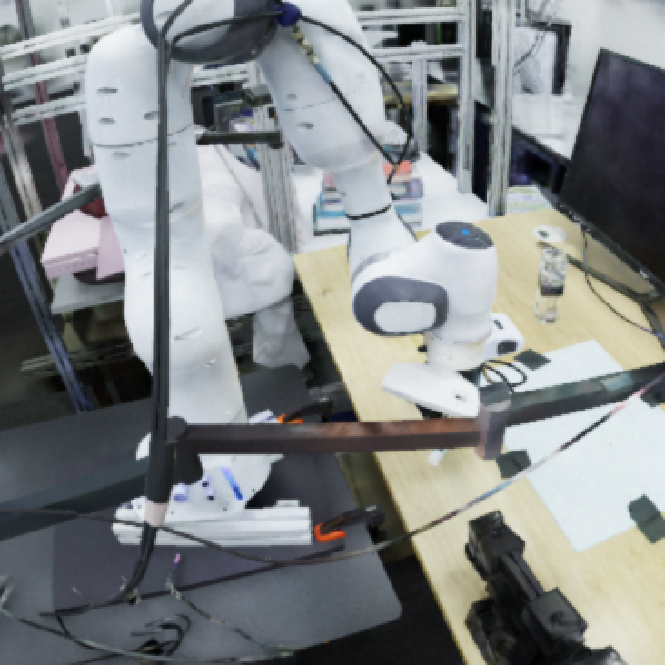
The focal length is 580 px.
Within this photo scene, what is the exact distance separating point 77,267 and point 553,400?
4.152ft

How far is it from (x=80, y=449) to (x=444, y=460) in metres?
0.664

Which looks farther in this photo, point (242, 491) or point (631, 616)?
point (242, 491)

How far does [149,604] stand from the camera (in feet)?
2.486

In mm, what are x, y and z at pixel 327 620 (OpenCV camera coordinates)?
(-9, 392, 728)

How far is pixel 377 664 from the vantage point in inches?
51.38

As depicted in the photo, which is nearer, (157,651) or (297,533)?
(157,651)

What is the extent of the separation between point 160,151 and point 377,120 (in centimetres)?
29.7

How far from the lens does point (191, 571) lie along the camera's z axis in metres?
0.788

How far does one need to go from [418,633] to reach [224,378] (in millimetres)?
1030

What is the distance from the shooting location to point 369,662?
4.301 feet

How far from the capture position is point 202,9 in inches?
15.90

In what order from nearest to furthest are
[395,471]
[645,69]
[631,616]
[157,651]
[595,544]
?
[631,616] < [157,651] < [595,544] < [395,471] < [645,69]

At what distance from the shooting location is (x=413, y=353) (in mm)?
1101

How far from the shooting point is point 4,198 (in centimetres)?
122.7

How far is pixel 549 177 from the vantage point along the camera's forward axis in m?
2.367

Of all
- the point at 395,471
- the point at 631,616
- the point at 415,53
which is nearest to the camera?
the point at 631,616

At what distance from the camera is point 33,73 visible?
126.1 centimetres

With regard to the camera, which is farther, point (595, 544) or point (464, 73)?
point (464, 73)

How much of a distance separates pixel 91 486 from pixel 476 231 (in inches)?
19.45

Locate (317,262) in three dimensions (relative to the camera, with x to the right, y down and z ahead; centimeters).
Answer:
(-3.8, -16.9, 140.4)

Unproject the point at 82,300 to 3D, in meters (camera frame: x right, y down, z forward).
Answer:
(-0.667, -0.081, 1.458)

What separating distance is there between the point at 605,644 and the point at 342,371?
0.655 metres
